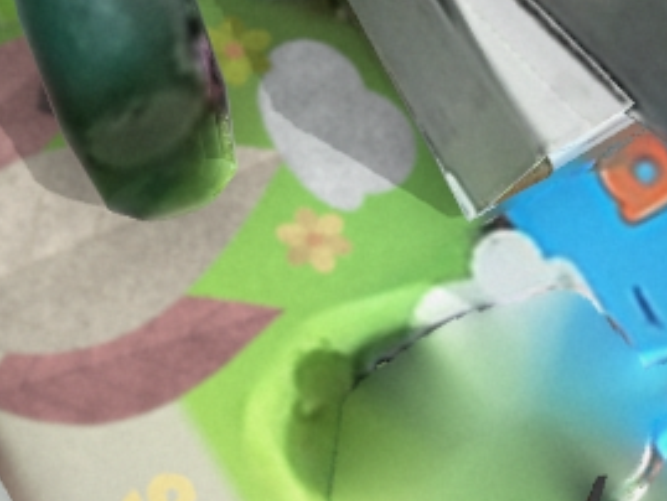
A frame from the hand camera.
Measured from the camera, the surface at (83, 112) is 170 mm away.
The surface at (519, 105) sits 153 mm from the camera.
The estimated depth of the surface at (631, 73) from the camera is 149 mm.
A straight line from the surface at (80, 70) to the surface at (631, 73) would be 86 mm long.
